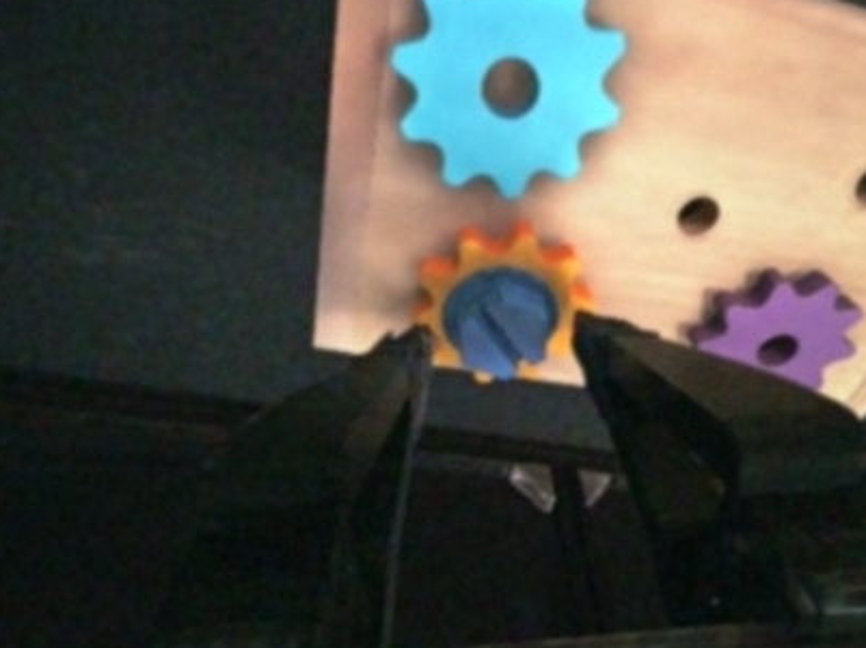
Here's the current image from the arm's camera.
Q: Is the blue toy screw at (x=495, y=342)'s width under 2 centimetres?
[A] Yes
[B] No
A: [B] No
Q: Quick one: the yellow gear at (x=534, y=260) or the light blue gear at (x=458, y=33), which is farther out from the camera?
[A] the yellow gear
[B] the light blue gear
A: [A] the yellow gear
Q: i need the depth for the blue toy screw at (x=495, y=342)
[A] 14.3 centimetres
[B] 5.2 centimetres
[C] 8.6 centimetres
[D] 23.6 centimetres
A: [A] 14.3 centimetres
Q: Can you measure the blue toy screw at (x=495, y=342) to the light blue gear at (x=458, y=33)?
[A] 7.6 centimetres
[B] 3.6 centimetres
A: [A] 7.6 centimetres
